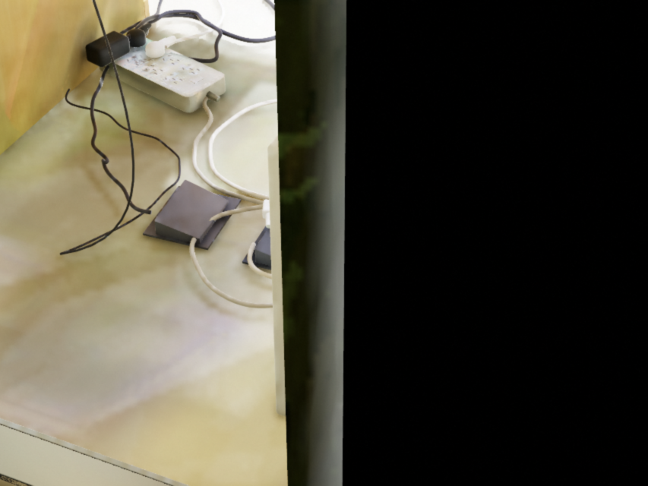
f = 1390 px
**Less than 2 m between the lens and the point at (597, 343)? (yes/no)**
yes

**Can you measure the white power strip near (149, 64) to the point at (597, 343) in m? Just the number.**
1.33

**Report the depth value at the point at (254, 39). Give it in m. Just the number.**
2.38

**how far is it the point at (254, 39) to the point at (82, 83)
Give it in m. Just the number.**
0.30

